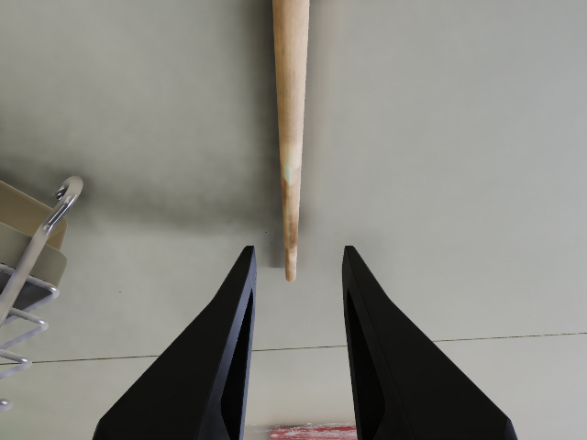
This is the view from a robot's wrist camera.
Seen from the camera, the wooden chopstick at (286, 35) lies at a depth of 8 centimeters.
Looking through the camera, the wire basket at (44, 269) is about 11 centimeters away.
Along the optical axis, the spot at pixel (324, 308) is offset behind the spot at pixel (49, 134) by 8 centimeters.
The Euclidean distance from the wire basket at (44, 269) to the wooden chopstick at (286, 35) measures 9 centimeters.
The camera sees the spot at pixel (242, 181) at a depth of 13 centimeters.
The spot at pixel (387, 132) is at a depth of 11 centimeters.
